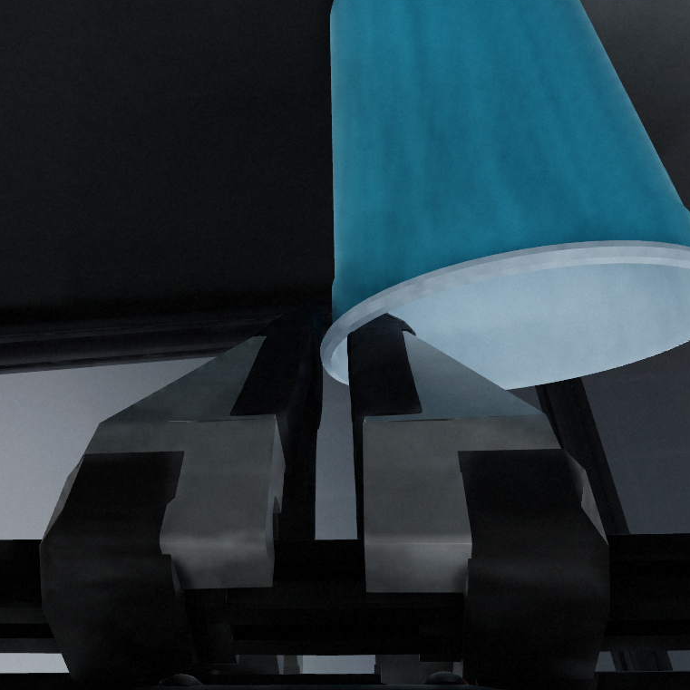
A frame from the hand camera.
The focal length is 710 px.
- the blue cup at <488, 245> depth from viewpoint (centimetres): 12.6
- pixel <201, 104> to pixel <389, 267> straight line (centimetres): 13.9
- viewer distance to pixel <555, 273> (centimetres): 19.9
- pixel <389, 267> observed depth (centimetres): 13.6
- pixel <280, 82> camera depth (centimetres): 23.8
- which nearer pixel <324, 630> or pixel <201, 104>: pixel <324, 630>
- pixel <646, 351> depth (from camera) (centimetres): 18.1
